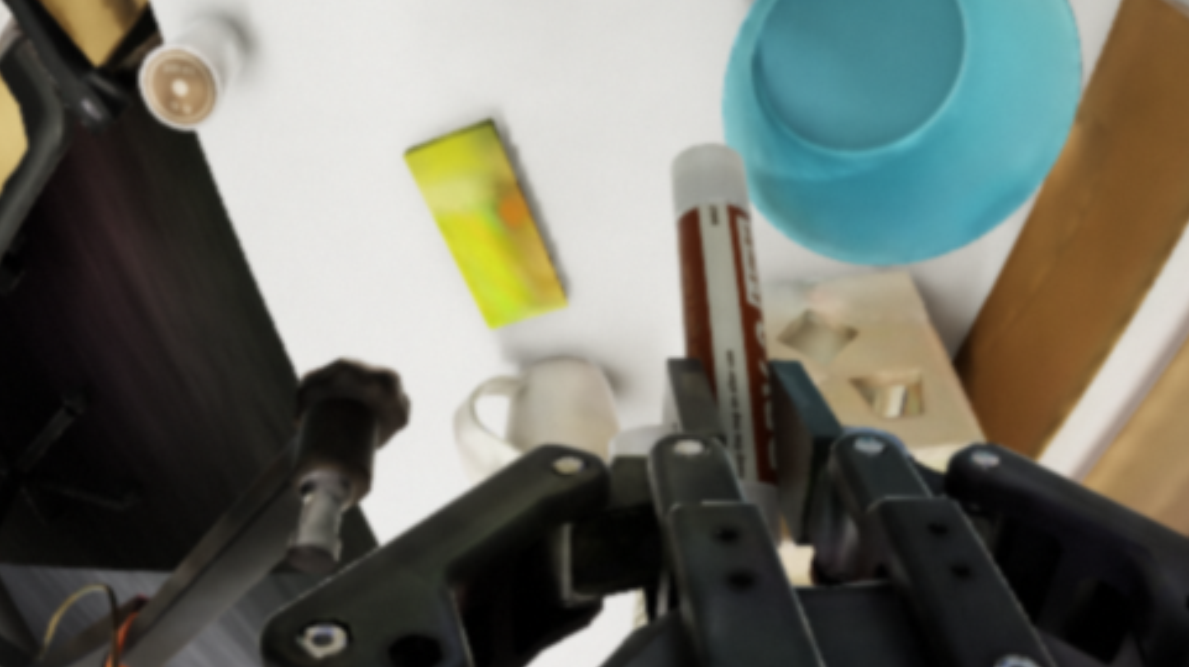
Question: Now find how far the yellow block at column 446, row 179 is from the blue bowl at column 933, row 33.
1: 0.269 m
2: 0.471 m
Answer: 1: 0.269 m

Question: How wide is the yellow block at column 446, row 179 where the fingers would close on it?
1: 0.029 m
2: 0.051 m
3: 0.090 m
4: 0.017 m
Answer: 2: 0.051 m

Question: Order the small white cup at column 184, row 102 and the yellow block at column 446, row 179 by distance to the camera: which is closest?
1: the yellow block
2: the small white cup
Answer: 2: the small white cup

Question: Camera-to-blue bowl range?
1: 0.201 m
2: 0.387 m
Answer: 2: 0.387 m

